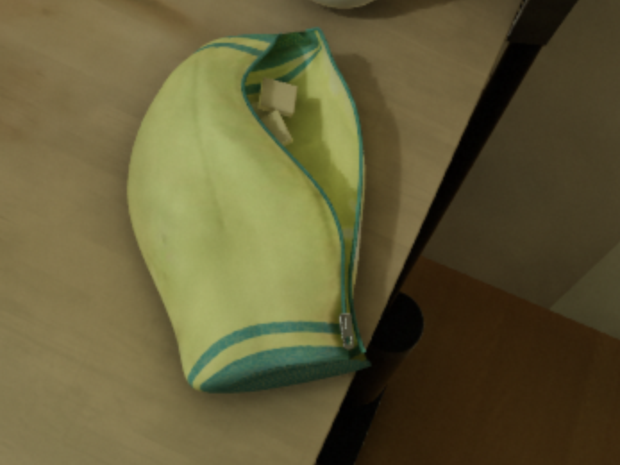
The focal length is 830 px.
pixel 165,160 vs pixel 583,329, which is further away pixel 583,329
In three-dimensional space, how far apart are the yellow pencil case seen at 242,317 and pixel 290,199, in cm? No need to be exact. 6 cm
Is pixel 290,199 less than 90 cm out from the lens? yep
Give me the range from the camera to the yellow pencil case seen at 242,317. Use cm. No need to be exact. 37 cm
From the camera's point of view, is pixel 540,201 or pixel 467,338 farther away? pixel 467,338
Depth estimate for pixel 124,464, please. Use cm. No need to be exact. 38 cm
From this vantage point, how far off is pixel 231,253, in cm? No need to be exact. 38 cm
